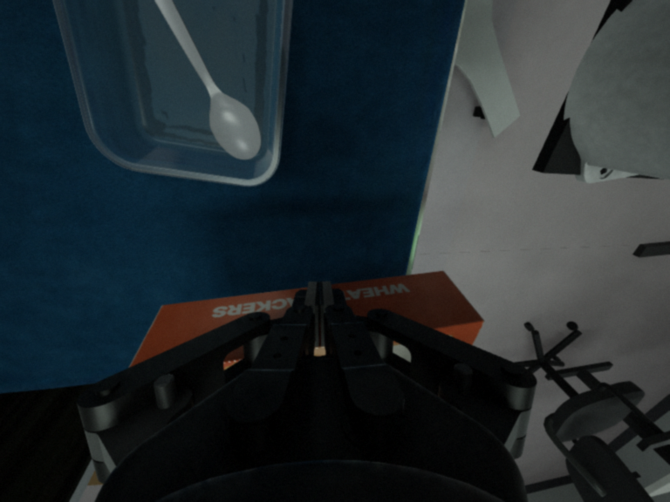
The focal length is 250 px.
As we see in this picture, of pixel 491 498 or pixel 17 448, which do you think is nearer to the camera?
pixel 491 498

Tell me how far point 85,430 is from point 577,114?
36.2 cm

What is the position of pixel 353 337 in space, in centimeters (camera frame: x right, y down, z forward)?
(0.6, 2.9, 8.4)

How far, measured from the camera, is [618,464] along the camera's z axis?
1.100 metres

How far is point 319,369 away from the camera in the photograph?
0.076m

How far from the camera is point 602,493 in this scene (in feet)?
3.874

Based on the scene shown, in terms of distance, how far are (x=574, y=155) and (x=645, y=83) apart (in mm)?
75

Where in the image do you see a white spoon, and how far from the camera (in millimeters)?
(234, 139), 201 millimeters

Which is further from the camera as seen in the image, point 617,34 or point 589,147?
point 589,147

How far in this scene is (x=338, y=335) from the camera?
8.3cm

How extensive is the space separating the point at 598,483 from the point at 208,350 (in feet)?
6.676

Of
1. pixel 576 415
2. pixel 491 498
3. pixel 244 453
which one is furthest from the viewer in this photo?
pixel 576 415

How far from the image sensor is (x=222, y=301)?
0.164 m

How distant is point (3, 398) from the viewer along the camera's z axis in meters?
0.465

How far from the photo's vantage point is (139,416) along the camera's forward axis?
6.8cm

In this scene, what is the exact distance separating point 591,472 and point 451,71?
6.590ft

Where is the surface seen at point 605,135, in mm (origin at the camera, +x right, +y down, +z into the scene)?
(234, -100, 218)

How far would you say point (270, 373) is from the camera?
0.205 feet
